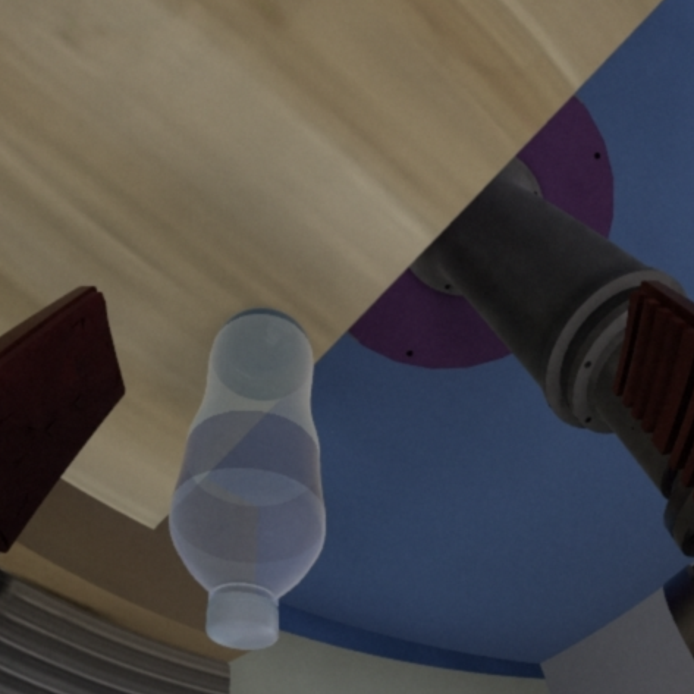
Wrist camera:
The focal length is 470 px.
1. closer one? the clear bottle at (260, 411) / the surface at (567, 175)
Depth-wise, of the clear bottle at (260, 411) and the surface at (567, 175), the nearer is the clear bottle at (260, 411).
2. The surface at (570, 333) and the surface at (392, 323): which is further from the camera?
When the surface at (570, 333) and the surface at (392, 323) are compared by camera distance, the farther is the surface at (392, 323).
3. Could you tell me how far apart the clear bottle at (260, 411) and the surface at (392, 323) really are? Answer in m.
The actual distance between the clear bottle at (260, 411) and the surface at (392, 323) is close to 0.605 m.
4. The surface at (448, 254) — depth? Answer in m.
The camera is separated from the surface at (448, 254) by 0.589 m.
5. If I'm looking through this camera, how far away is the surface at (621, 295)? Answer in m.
The depth of the surface at (621, 295) is 0.325 m.
